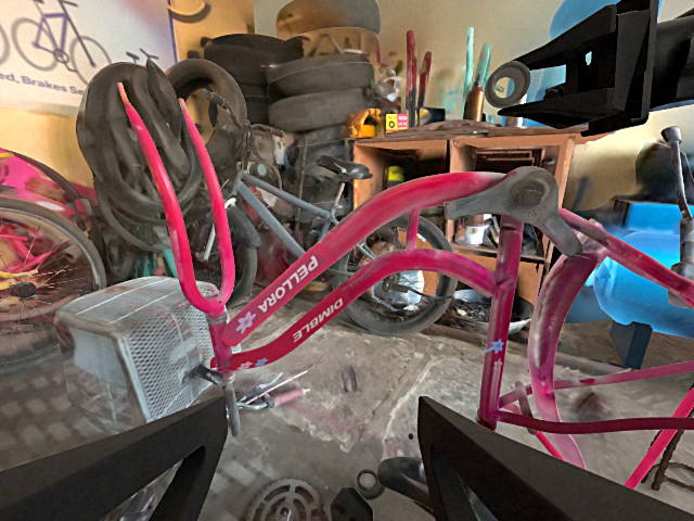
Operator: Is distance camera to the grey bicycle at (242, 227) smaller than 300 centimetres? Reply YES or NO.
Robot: YES
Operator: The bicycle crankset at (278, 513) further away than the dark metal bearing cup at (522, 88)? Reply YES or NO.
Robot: YES
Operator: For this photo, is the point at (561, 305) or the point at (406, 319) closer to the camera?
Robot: the point at (561, 305)
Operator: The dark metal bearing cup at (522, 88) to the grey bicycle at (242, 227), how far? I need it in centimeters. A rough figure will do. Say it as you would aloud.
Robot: one hundred nine centimetres
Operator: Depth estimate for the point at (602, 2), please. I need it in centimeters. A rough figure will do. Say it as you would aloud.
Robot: eighty-two centimetres
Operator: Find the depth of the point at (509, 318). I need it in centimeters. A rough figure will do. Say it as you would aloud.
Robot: forty centimetres
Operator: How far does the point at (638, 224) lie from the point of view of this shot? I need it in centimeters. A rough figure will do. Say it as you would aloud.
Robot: ninety-two centimetres
